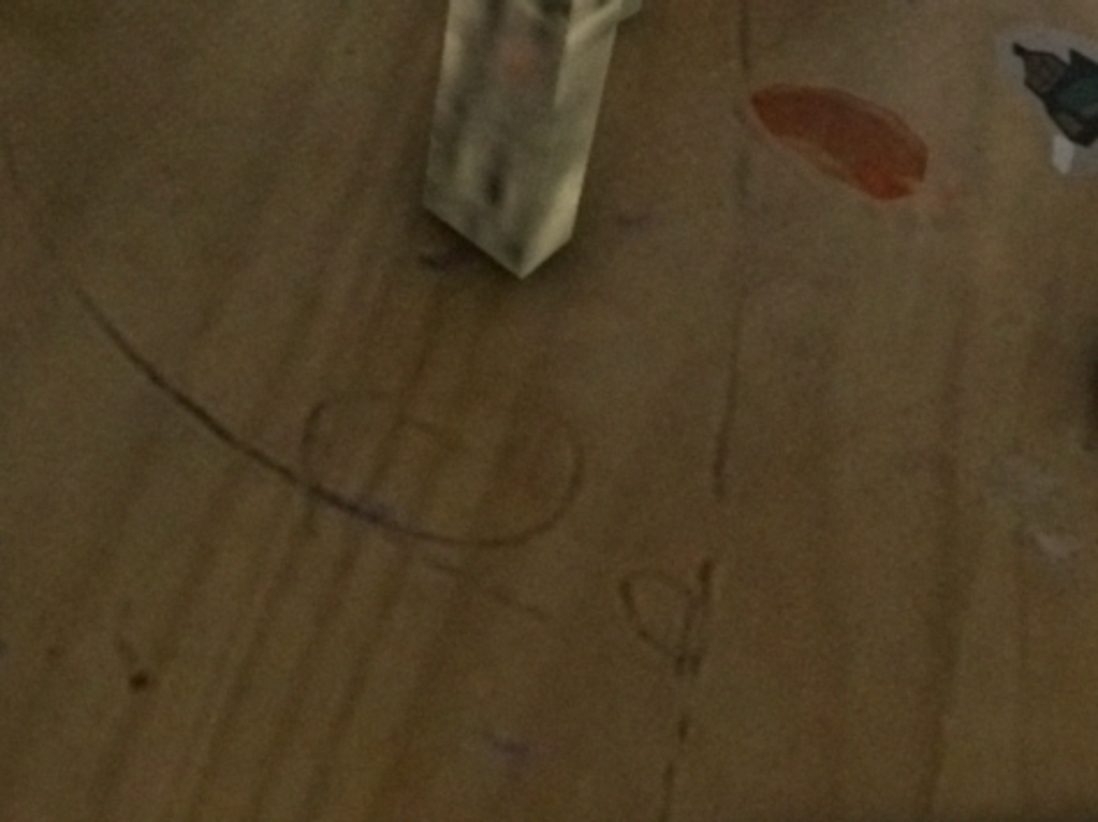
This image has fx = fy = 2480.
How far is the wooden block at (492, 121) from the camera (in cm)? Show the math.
Physical span ~ 2.9 cm
Endpoints: (435, 109), (592, 143)
Span in pixels = sqrt((592 - 435)**2 + (143 - 109)**2) = 161 px
Depth = focal length * physical span / span in pixels = 2480 * 2.9 / 161 = 44.7 cm
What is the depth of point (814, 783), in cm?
42.9
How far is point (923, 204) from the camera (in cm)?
50.2
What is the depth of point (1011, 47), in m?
0.531
